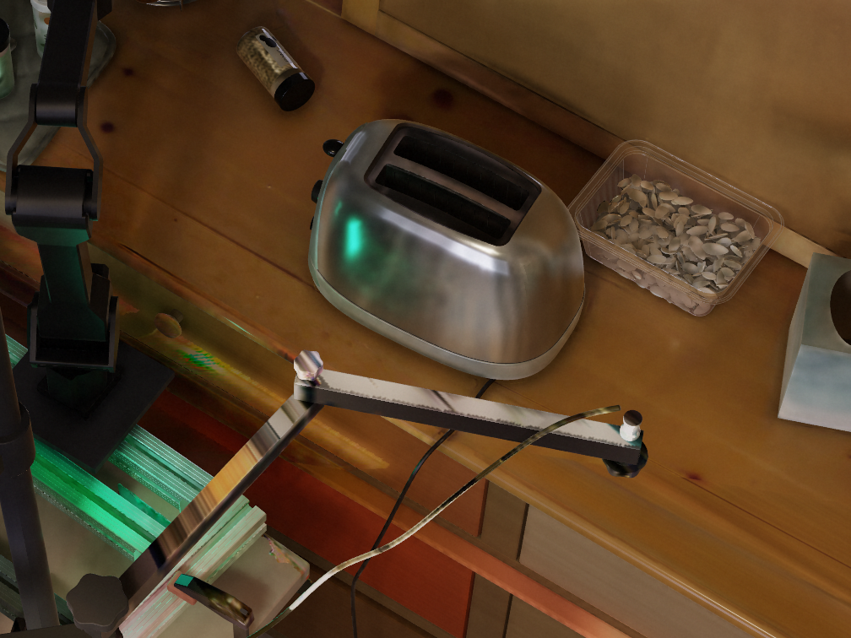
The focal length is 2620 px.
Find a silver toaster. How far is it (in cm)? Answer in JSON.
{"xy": [508, 276], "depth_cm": 248.4}
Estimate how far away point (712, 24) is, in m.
2.52
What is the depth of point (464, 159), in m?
2.55
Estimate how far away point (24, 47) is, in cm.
280.8
